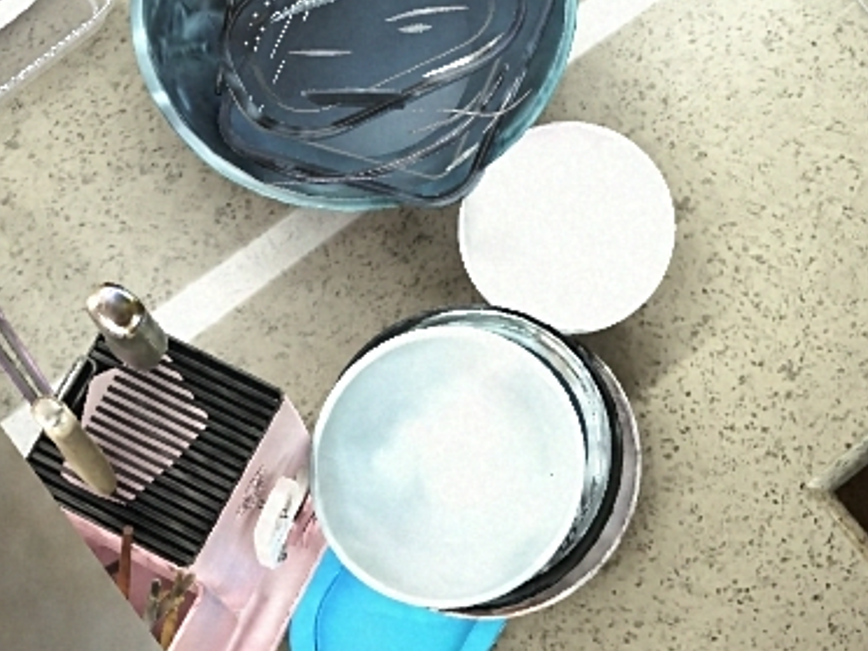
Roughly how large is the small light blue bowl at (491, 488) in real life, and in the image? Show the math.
Real size ≈ 14.9 cm
Opposite edges: (347, 567), (545, 369)
Apparent size = √((545 - 347)² + (567 - 369)²) = 280 px
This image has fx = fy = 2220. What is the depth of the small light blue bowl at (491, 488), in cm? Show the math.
Depth = focal length × real size / apparent size = 2220 × 14.9 / 280 = 118.1 cm
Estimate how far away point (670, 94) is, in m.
1.391
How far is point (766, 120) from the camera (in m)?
1.390
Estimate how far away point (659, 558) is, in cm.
129.5
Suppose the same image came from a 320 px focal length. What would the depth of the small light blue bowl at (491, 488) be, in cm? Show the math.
Depth = focal length × real size / apparent size = 320 × 14.9 / 280 = 17.0 cm
